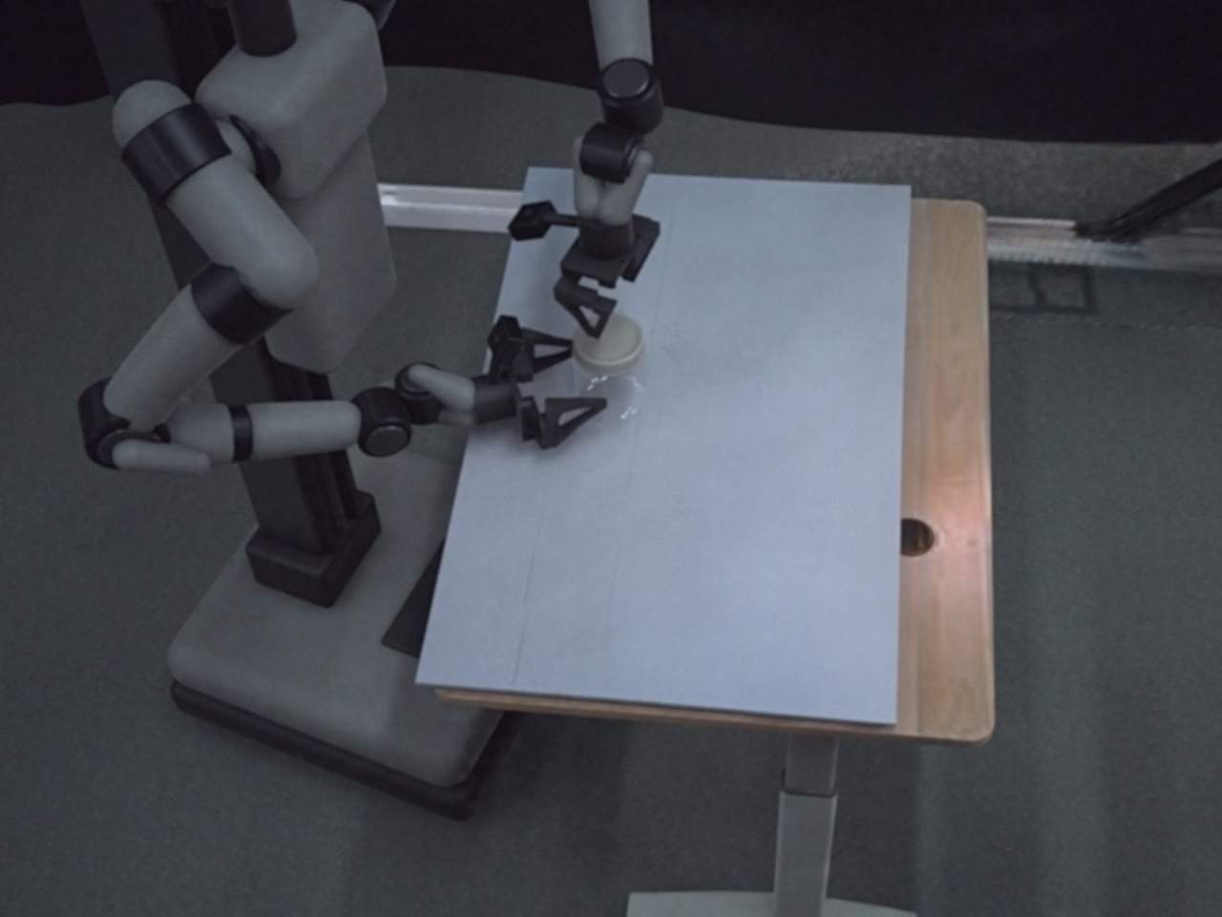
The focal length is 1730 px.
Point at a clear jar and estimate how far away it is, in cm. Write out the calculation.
Pixel: (630, 389)
Endpoints: (576, 391), (648, 388)
Apparent size = √((648 - 576)² + (391 - 388)²) = 72 px
Physical size ≈ 8.2 cm
Distance = focal length · physical size / apparent size = 1730 · 8.2 / 72 = 197.0 cm
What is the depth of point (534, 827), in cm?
241.5
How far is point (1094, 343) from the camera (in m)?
2.94
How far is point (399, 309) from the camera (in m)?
3.06
